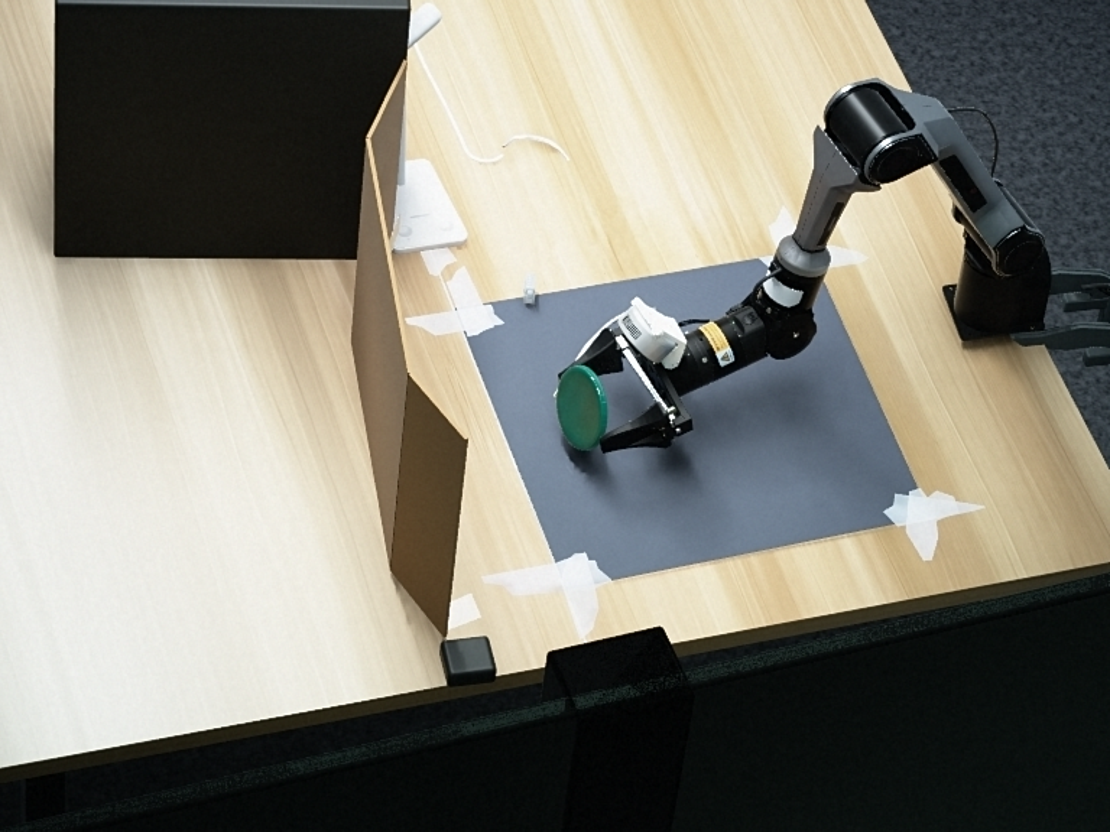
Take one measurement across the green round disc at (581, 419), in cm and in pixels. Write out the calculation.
Real size ~ 8.8 cm
Edges: (581, 365), (581, 450)
Size in the image = 450 - 365 = 85 px
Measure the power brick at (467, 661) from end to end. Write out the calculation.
Real size ~ 5.2 cm
Edges: (442, 664), (494, 658)
Size in the image = sqrt((494 - 442)**2 + (664 - 658)**2) = 52 px
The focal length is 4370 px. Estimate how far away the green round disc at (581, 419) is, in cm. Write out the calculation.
Depth = focal length * real size / size in the image = 4370 * 8.8 / 85 = 452.4 cm
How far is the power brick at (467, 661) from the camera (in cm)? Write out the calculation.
Depth = focal length * real size / size in the image = 4370 * 5.2 / 52 = 437.0 cm
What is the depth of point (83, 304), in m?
4.621
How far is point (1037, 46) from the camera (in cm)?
609.0
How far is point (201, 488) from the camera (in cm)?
446.3
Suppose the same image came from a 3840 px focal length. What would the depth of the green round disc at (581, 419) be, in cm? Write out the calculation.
Depth = focal length * real size / size in the image = 3840 * 8.8 / 85 = 397.6 cm
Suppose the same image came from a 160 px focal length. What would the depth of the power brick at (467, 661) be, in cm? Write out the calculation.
Depth = focal length * real size / size in the image = 160 * 5.2 / 52 = 16.0 cm
